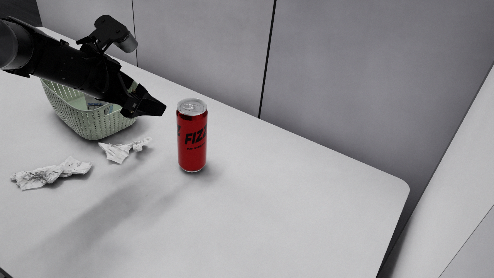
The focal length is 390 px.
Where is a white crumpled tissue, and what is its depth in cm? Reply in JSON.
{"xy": [34, 176], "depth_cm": 72.6}
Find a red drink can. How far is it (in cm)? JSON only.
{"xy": [197, 125], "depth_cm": 70.5}
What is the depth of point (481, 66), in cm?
65.2
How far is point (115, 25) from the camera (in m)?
0.584
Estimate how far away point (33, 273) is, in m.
0.586
